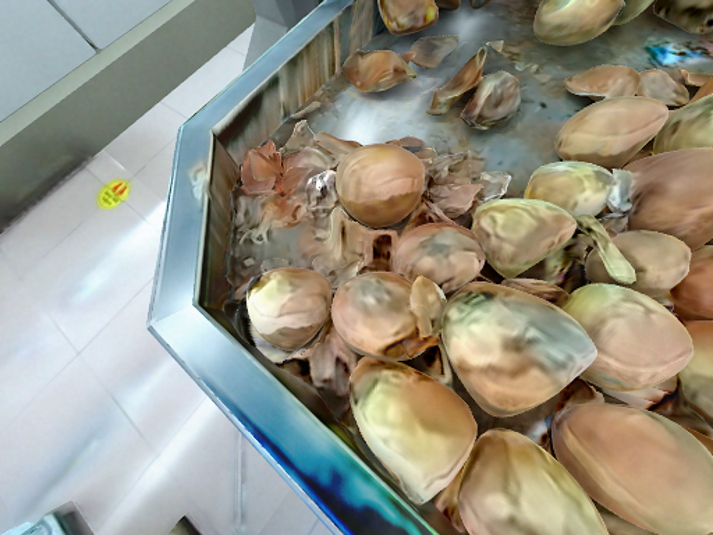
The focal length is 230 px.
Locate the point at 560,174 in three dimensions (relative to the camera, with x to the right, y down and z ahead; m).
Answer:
(0.206, -0.094, 0.237)

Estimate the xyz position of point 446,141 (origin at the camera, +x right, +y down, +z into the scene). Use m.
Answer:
(0.124, -0.175, 0.325)

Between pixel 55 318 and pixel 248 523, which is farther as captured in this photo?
pixel 55 318

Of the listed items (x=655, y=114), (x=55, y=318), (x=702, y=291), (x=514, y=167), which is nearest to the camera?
(x=702, y=291)

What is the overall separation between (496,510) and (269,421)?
16.2 centimetres

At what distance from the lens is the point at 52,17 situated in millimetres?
1137

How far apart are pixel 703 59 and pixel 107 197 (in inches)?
83.19

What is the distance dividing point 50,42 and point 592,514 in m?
2.337

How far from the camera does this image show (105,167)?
4.515 feet

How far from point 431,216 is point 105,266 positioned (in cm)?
161.1

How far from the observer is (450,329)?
0.181m

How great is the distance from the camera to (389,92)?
0.363m

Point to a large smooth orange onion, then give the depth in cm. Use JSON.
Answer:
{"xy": [368, 194], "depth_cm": 22.2}

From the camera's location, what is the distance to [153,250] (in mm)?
1173

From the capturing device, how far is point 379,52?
1.164 feet

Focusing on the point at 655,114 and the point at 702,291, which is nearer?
the point at 702,291

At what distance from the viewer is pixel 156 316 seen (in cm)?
21.1

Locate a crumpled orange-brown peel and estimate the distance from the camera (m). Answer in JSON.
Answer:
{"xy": [382, 63], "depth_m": 0.347}

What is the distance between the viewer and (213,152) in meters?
0.283
